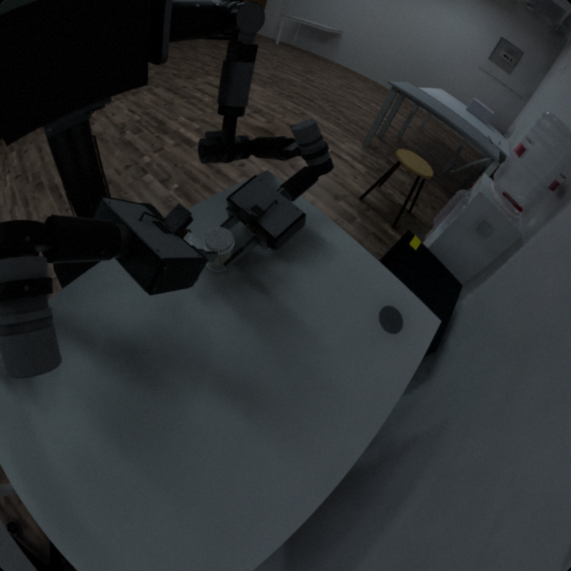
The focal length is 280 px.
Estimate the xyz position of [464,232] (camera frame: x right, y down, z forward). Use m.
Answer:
(0.835, -0.248, 1.087)

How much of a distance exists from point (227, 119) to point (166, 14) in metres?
0.368

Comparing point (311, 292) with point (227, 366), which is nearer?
point (227, 366)

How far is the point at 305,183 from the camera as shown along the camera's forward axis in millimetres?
540

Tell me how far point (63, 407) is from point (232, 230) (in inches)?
19.21

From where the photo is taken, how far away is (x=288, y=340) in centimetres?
48.9

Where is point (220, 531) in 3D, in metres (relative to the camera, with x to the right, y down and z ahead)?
(-0.100, 0.379, 0.297)

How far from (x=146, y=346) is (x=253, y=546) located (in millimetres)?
378

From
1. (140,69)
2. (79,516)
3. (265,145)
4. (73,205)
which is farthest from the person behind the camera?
(73,205)

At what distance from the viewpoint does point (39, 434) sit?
284 mm

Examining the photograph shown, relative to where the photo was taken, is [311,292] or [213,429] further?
[311,292]

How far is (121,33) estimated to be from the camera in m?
0.295

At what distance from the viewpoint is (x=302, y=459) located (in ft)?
1.272

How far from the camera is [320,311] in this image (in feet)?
1.754

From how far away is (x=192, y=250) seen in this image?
324mm

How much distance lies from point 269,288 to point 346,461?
1.150 ft

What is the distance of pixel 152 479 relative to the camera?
0.316m
